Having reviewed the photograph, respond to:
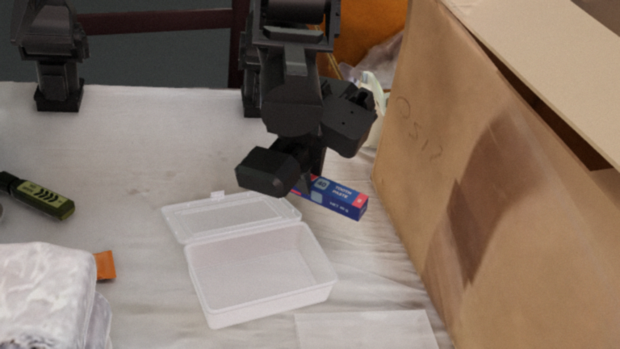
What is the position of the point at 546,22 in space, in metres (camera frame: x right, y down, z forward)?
(0.233, -0.150, 0.612)

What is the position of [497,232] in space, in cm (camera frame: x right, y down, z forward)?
(17.9, 5.5, 59.2)

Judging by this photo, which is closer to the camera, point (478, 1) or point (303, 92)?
point (303, 92)

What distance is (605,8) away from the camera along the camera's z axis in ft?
2.306

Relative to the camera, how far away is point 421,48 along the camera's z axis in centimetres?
72.3

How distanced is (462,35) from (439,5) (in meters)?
0.060

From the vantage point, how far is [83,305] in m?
0.495

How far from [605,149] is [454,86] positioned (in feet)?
0.706

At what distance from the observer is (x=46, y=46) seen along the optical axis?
85.4 cm

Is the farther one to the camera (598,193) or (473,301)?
(473,301)

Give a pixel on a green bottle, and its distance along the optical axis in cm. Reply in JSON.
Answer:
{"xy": [30, 195], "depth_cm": 76.4}

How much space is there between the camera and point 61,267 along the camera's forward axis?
1.670ft

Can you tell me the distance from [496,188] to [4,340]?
435 mm

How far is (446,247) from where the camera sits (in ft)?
2.278

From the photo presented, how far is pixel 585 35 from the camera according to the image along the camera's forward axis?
59.0 cm

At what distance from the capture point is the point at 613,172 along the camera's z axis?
0.481 metres

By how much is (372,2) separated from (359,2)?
32mm

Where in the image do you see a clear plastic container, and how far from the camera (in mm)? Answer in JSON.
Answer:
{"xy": [250, 255], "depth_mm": 756}

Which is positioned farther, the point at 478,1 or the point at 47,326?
the point at 478,1
